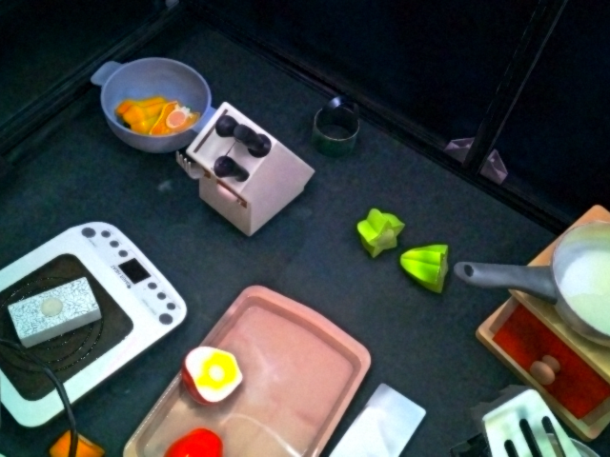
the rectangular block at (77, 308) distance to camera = 65.3 cm
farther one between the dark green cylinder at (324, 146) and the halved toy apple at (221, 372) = The dark green cylinder
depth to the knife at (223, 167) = 63.2 cm
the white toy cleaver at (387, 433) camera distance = 67.2 cm
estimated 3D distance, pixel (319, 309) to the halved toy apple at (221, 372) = 12.9 cm
